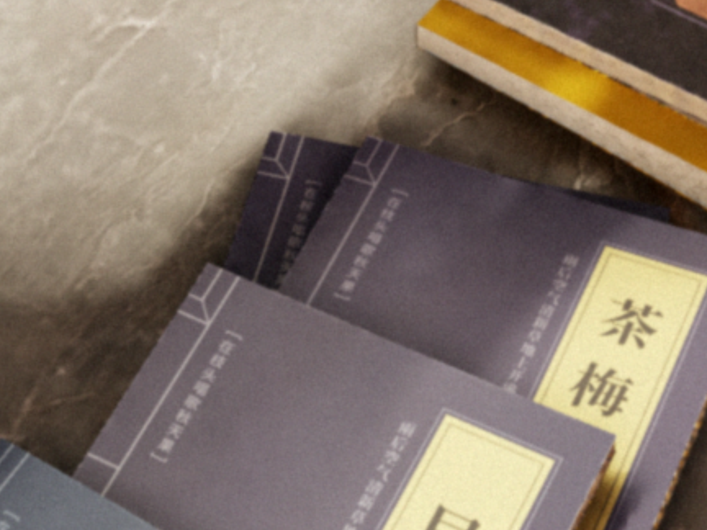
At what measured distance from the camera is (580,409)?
1.834ft

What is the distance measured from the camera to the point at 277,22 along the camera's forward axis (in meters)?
0.670

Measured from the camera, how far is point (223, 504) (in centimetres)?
53.5

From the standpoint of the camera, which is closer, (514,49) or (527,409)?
(527,409)

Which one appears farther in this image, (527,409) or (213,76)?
(213,76)

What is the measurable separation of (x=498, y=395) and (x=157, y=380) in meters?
0.096

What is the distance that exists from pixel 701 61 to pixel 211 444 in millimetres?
175

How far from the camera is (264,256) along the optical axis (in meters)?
0.607

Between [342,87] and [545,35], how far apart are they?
11.7 centimetres

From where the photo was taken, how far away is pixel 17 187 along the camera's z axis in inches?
24.73

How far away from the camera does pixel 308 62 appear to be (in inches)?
25.99

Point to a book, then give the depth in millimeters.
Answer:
[522, 66], 631 millimeters

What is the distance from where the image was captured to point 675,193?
634mm

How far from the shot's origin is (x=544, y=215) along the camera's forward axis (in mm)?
599

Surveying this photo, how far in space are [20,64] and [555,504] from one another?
248 millimetres

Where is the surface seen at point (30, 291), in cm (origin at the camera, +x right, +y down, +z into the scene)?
(-10.0, 0.8, 60.6)

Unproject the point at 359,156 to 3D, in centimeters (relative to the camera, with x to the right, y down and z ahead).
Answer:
(0.2, -3.4, 61.8)
